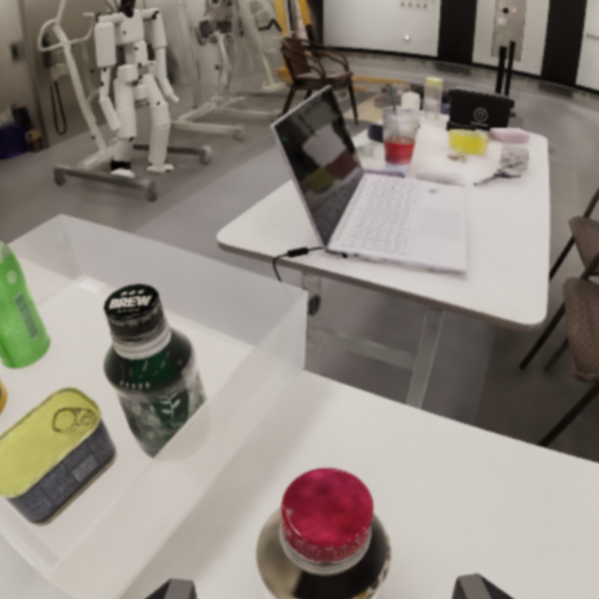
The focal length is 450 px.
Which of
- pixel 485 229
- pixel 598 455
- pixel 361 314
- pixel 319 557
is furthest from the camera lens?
pixel 361 314

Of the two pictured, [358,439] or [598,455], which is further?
[598,455]

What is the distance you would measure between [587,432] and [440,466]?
1234 millimetres

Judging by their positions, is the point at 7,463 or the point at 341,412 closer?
the point at 7,463

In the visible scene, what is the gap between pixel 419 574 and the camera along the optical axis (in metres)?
0.246

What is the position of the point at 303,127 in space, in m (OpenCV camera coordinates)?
(0.007, -0.301, 0.742)

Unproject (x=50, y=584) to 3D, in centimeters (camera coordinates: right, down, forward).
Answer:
(-17.1, 19.5, 23.0)

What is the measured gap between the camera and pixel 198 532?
0.899 ft

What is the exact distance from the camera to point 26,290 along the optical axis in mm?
369

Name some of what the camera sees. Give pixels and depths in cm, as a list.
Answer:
- rectangular can (41, 474): 24.5 cm
- laptop (319, 174): 77.4 cm

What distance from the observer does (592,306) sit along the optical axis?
1.060m

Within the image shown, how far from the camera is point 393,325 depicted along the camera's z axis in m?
1.640

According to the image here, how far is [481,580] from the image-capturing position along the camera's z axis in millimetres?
96

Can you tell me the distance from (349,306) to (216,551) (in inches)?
59.03

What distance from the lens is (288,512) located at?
15.5 centimetres

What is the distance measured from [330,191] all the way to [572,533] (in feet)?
2.235

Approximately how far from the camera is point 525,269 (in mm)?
715

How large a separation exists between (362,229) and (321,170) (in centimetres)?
13.1
